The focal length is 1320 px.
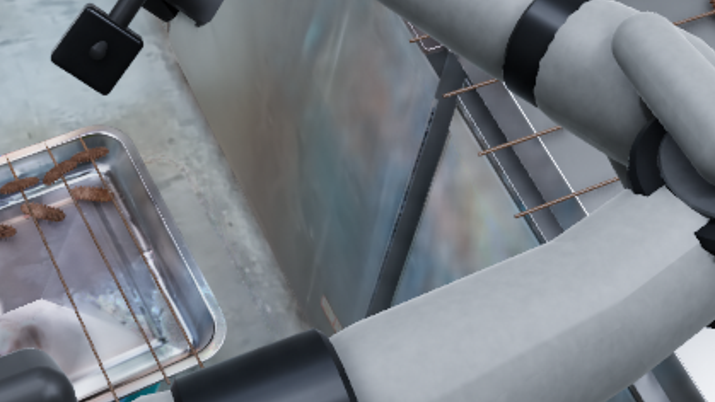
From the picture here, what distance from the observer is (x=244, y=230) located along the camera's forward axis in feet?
5.941

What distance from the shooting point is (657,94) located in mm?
568

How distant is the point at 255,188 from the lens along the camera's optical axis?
1.663 meters

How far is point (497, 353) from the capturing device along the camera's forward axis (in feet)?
1.660

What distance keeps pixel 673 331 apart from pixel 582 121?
0.126 m

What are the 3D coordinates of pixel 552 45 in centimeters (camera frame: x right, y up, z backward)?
(9.3, 7.4, -62.0)

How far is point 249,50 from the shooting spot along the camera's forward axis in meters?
1.514

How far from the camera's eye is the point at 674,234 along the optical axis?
53.6 centimetres

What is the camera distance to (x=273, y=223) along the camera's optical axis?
1.637m

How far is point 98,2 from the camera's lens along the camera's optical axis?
1974mm

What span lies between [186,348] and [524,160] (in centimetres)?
50.6

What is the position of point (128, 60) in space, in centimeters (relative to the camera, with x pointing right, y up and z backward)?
(-14.0, 8.7, -81.6)

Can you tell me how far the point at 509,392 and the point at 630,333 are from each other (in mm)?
57

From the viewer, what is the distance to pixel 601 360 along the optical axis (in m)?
0.519

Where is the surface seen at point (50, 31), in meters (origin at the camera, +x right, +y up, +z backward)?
(-0.445, 0.248, -1.934)

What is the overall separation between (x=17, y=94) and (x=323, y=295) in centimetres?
60.0
